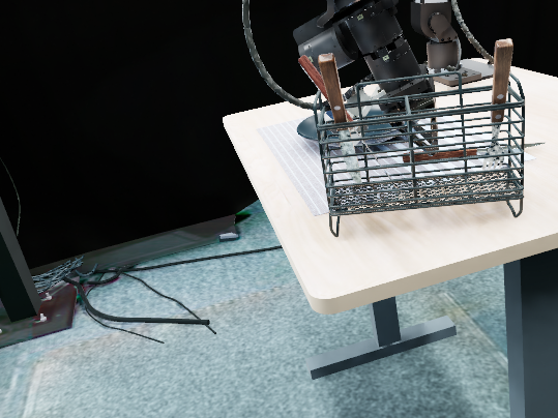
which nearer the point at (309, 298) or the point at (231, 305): the point at (309, 298)
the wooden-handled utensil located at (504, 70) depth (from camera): 0.5 meters
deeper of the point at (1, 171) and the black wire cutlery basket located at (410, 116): the point at (1, 171)
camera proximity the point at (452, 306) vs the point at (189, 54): the point at (452, 306)
